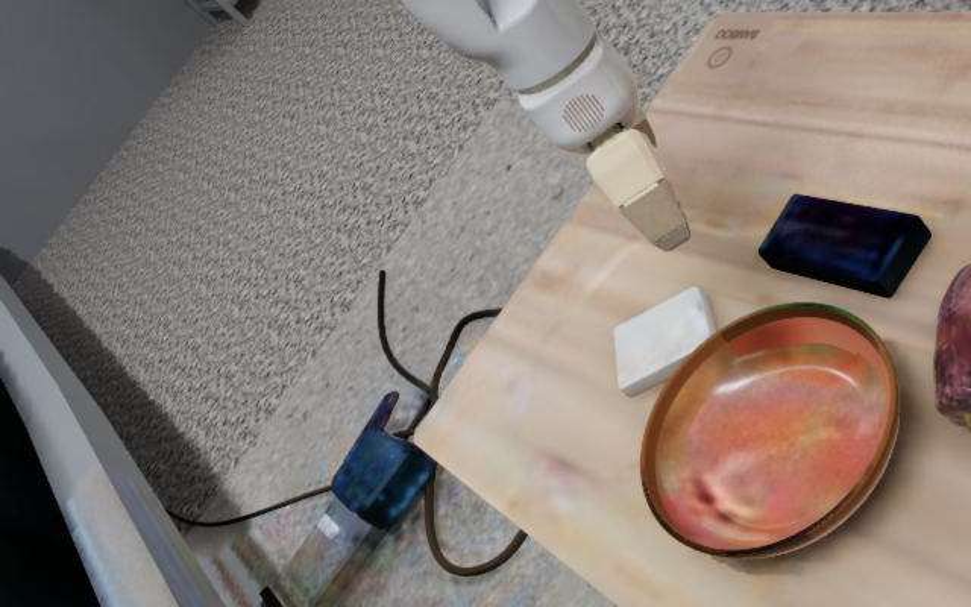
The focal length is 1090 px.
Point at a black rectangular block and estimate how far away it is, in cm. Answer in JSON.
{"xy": [807, 231], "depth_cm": 90.3}
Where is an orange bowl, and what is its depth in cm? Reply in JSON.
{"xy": [794, 463], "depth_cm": 80.2}
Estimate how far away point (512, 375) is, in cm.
111.2
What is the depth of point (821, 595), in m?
0.74
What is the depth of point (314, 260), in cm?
271.5
